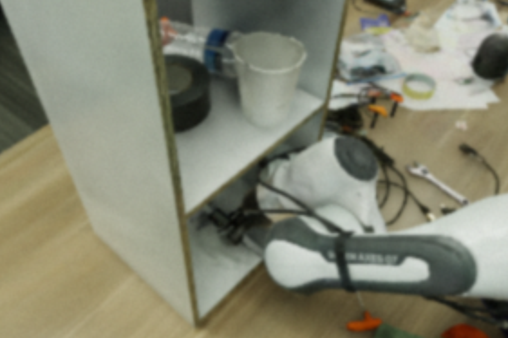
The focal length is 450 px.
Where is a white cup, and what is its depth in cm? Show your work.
Pixel: (263, 94)
Edge pixels: (268, 32), (268, 130)
Span in the image = 130 - 32 = 98 px
True span: about 13.0 cm
Distance from the camera = focal length * true span / span in the image = 450 * 13.0 / 98 = 59.7 cm
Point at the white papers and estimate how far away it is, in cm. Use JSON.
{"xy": [449, 65], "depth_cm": 125.8}
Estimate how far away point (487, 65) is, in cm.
117.1
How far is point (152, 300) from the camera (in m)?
0.814
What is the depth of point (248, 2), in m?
0.670
